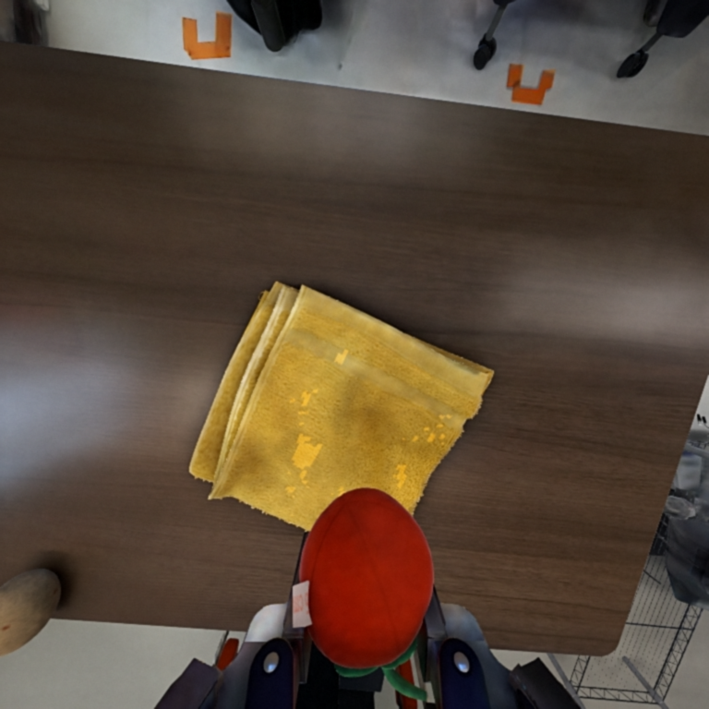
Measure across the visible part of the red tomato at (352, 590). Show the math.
Physical size ~ 4.7 cm
Edge pixels: (292, 587), (431, 596)
Apparent size = sqrt((431 - 292)**2 + (596 - 587)**2) = 139 px
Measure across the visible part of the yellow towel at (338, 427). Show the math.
Physical size ~ 17.3 cm
Edge pixels: (223, 377), (433, 470)
Apparent size = sqrt((433 - 223)**2 + (470 - 377)**2) = 230 px
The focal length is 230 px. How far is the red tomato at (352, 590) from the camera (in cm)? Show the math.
Depth = focal length * physical size / apparent size = 230 * 4.7 / 139 = 7.8 cm
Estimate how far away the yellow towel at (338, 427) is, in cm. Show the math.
Depth = focal length * physical size / apparent size = 230 * 17.3 / 230 = 17.3 cm
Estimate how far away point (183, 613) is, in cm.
20.8
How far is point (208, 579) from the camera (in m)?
0.20
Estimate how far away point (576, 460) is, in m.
0.19
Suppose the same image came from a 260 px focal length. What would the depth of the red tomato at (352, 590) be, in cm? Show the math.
Depth = focal length * physical size / apparent size = 260 * 4.7 / 139 = 8.8 cm
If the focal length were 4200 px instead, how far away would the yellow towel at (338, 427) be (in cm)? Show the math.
Depth = focal length * physical size / apparent size = 4200 * 17.3 / 230 = 315.9 cm
